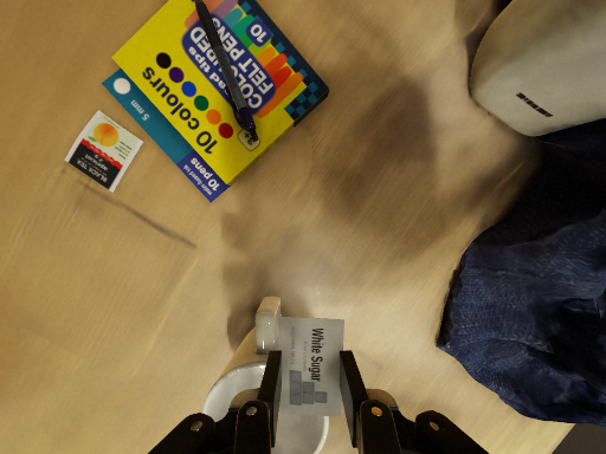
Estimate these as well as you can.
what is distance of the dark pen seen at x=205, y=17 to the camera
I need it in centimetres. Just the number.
20.9

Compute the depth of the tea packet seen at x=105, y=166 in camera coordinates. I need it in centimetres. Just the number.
24.0

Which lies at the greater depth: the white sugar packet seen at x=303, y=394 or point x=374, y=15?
point x=374, y=15

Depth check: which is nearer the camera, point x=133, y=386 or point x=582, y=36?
point x=582, y=36

